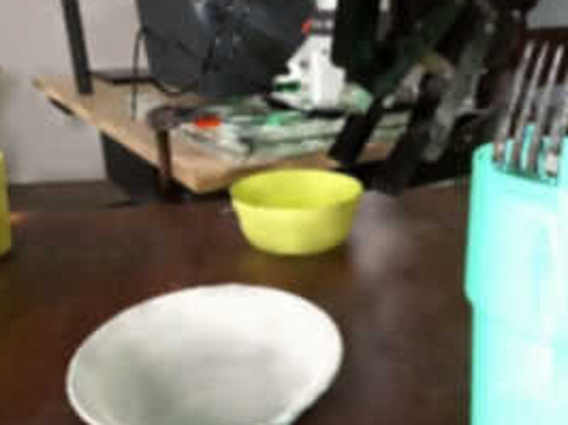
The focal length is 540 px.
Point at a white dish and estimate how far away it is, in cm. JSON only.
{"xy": [184, 349], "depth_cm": 32.3}
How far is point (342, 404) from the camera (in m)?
0.286
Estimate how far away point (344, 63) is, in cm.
26.9
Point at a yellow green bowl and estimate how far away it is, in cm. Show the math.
Position in the image: (295, 214)
Endpoints: (237, 211), (354, 211)
Span in the image = 354 - 237 = 117 px
Real span ≈ 10.0 cm
Depth = focal length · real span / span in the image = 540 · 10.0 / 117 = 46.2 cm
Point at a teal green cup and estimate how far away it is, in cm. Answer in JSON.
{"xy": [549, 295], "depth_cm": 18.8}
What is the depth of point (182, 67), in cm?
101.9
